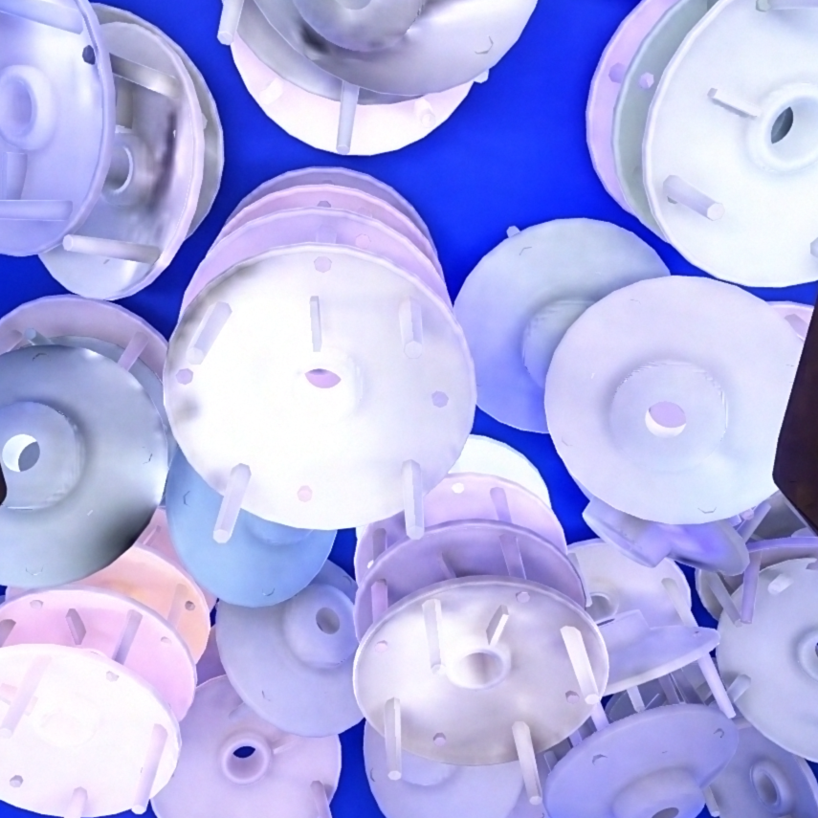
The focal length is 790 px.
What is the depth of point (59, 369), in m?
0.27
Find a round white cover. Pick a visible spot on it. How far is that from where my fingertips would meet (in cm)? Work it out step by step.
Where the fingertips would meet: pixel (382, 387), depth ≈ 7.5 cm
Round white cover: pixel (246, 413), depth ≈ 22.5 cm
Ahead = object depth − fingertip depth = 22.5 − 7.5 = 15.0 cm
Right of the fingertips ≈ -3.4 cm
Down from the fingertips ≈ 0.1 cm
Distance = √(ahead² + right² + down²) = √(15.0² + (-3.4)² + 0.1²) = 15.4 cm
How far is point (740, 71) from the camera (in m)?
0.21
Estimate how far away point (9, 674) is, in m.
0.27
